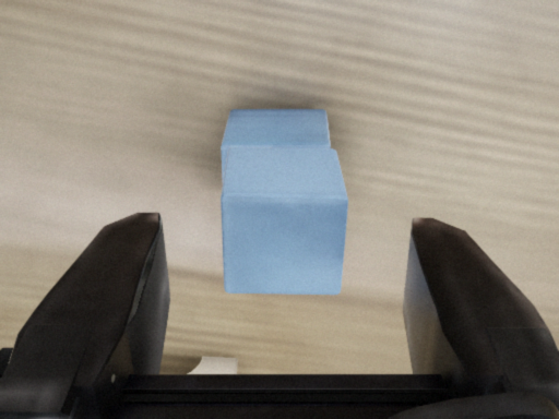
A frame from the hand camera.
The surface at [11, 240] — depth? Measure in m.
The camera is 0.209 m from the surface at [11, 240].

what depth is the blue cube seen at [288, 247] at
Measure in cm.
Its depth is about 14.6 cm.

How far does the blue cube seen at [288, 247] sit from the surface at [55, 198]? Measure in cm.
Around 9.5 cm.

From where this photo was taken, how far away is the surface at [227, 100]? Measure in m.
0.184 m or so.

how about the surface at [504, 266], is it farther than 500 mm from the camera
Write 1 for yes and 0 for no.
0

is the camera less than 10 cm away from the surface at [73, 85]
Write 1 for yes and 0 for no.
0

